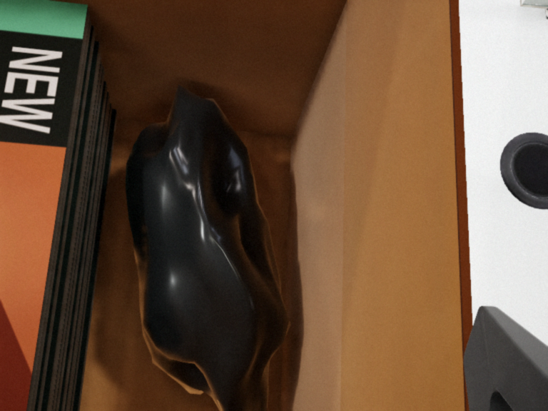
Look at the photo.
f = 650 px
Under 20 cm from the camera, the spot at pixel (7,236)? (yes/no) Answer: no
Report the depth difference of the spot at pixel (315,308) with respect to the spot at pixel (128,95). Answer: Just about -12.2 cm.
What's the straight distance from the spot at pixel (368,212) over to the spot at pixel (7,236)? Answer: That's roughly 20.1 cm.
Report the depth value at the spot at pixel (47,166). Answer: Roughly 37.5 cm from the viewpoint.
